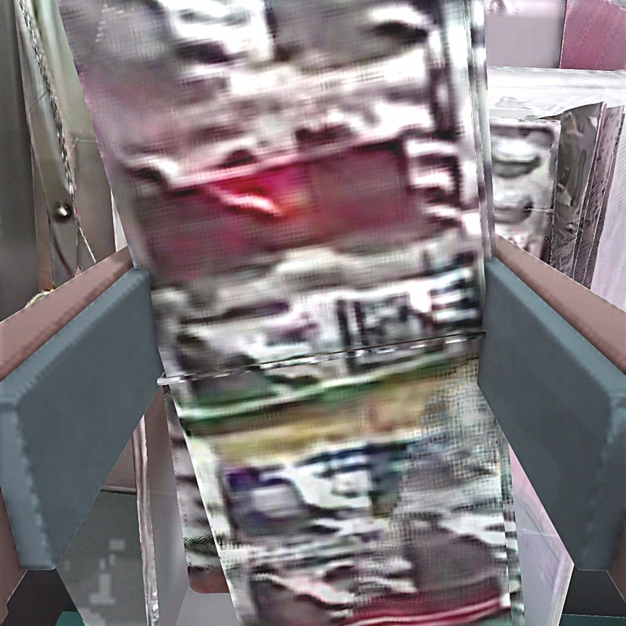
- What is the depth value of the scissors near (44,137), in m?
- 0.245 m
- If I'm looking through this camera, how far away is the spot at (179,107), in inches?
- 3.0 in
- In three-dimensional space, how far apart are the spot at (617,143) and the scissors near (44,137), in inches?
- 8.8 in
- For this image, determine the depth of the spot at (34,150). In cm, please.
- 24.7 cm
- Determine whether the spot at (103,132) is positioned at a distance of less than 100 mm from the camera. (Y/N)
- Y
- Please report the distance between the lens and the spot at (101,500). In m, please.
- 0.746 m
